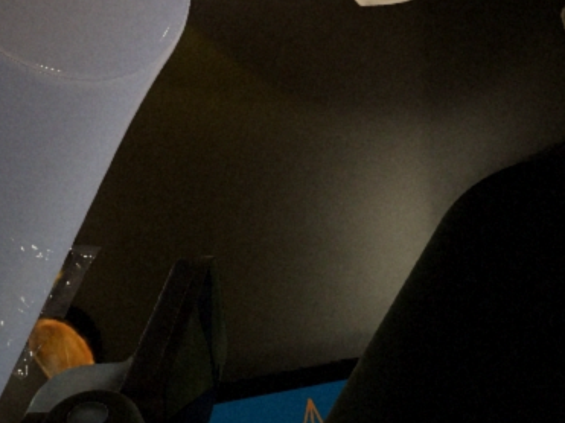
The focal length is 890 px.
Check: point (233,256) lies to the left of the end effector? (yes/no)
yes
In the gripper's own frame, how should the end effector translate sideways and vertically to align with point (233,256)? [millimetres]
left: 110 mm, down: 201 mm
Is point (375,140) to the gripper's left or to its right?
left
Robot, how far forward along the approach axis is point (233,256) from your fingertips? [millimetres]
343 mm
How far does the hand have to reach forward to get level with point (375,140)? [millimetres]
308 mm
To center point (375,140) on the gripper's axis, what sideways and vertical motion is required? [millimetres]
left: 19 mm, down: 107 mm
